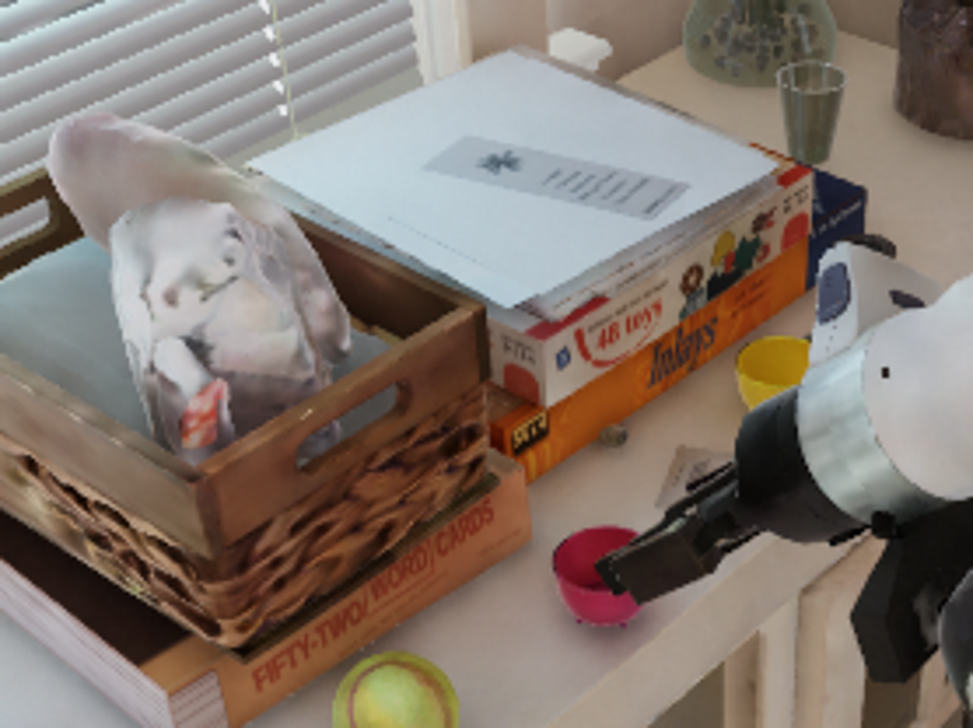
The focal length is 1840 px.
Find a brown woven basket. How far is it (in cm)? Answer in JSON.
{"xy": [229, 519], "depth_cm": 86.4}
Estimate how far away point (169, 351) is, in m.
0.848
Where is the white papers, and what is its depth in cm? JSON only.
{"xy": [505, 120], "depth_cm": 124.0}
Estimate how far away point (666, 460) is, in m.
1.152
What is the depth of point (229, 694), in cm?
95.4
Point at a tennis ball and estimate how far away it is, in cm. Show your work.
Pixel: (376, 715)
Edges: (333, 714), (458, 714)
Apparent size = 458 - 333 = 125 px
Actual size ≈ 6.2 cm
Distance = focal length × actual size / apparent size = 1840 × 6.2 / 125 = 91.3 cm
